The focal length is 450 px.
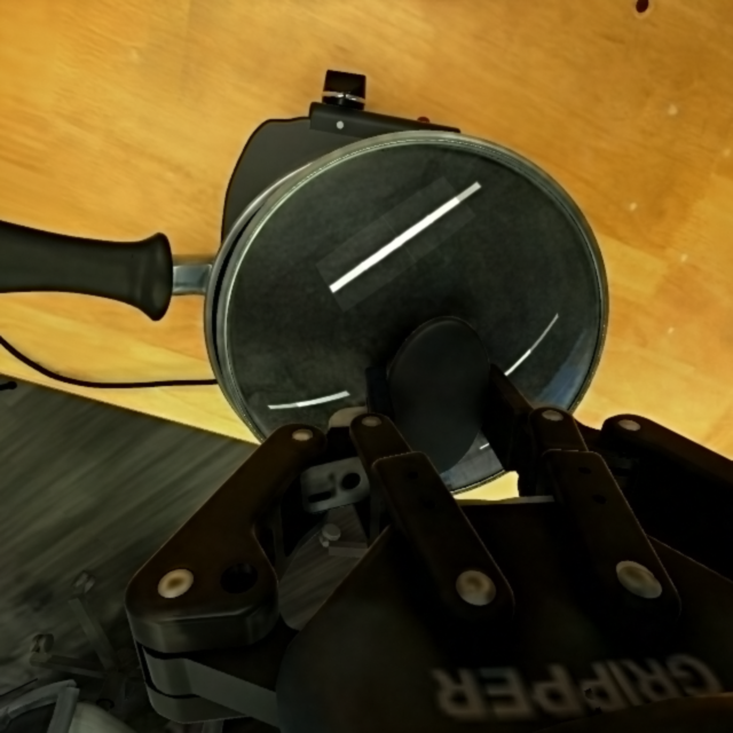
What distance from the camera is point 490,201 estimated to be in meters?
0.165

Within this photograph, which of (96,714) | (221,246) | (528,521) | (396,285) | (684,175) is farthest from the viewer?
(96,714)

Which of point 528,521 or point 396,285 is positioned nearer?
point 528,521

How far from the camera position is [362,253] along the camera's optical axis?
6.51 inches

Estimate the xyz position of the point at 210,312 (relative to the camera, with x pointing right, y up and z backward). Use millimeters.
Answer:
(-70, 24, -202)

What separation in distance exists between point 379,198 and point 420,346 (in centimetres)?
5.9

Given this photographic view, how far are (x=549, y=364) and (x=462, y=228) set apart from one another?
71mm

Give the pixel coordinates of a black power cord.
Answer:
(63,378)

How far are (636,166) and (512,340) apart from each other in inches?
11.24

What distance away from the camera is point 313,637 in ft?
0.220

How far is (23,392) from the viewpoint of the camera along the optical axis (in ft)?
3.943

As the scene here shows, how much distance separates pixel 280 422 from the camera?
200 mm

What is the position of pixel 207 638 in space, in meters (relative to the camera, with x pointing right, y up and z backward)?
(-0.025, -0.042, -0.070)

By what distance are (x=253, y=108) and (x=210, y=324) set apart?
0.211 m

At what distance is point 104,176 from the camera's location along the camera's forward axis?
341mm

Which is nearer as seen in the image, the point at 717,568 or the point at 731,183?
the point at 717,568

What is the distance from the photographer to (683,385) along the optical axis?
0.455m

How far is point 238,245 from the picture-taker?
172mm
